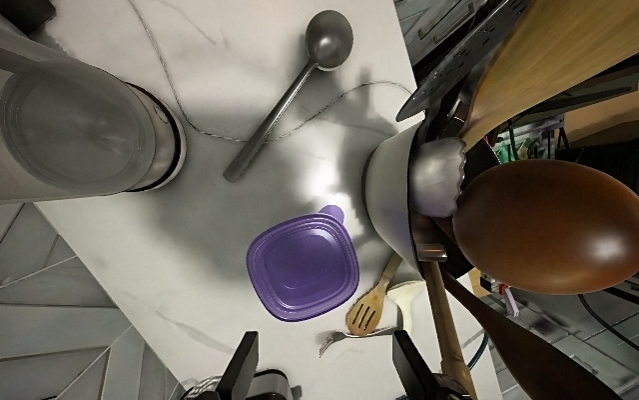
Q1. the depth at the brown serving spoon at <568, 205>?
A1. 89 millimetres.

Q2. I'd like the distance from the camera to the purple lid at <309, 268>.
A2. 305 millimetres.

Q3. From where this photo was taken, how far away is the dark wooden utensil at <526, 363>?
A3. 172 millimetres.

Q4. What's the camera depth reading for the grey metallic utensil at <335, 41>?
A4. 292 millimetres.

